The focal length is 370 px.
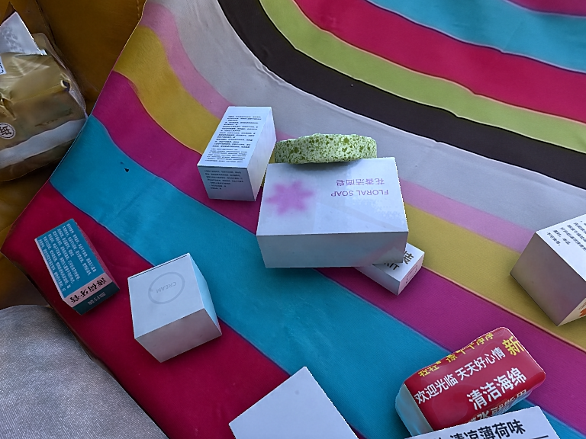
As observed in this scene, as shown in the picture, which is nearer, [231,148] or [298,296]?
[298,296]

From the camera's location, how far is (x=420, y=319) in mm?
222

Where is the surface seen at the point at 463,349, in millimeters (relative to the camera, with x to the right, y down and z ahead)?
(79, 60, 171)

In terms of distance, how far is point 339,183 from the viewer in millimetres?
238

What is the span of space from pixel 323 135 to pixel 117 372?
19.5 centimetres

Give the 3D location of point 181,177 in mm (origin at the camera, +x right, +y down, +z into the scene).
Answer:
(-101, -38, 336)

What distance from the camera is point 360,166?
24.7cm

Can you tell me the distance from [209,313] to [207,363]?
32mm

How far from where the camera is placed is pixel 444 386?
16.0cm

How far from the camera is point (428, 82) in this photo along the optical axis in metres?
0.383

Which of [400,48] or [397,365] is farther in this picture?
[400,48]

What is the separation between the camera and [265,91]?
1.294 ft

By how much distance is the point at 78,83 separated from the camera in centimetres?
39.7

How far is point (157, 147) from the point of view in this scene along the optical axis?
360mm

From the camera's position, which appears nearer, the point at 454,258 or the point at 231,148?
the point at 454,258

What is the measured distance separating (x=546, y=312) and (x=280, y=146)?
0.636 feet

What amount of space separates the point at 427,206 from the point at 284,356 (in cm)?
15.4
